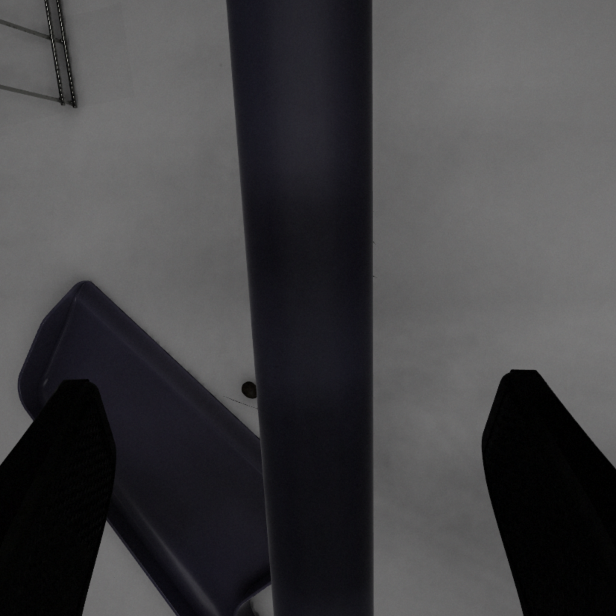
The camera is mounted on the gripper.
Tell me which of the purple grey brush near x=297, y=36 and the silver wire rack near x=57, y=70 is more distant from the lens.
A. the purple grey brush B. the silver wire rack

B

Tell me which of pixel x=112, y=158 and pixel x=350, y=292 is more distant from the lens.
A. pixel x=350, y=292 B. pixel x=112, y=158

B

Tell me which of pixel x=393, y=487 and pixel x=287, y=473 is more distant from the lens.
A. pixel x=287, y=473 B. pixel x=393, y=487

B

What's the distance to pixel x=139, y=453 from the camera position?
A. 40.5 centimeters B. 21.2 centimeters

A

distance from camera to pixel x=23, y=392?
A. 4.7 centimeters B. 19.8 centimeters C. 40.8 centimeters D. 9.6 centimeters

C

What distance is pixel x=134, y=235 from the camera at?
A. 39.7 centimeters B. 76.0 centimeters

A

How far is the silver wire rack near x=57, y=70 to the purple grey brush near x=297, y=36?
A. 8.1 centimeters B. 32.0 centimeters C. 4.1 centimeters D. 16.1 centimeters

B

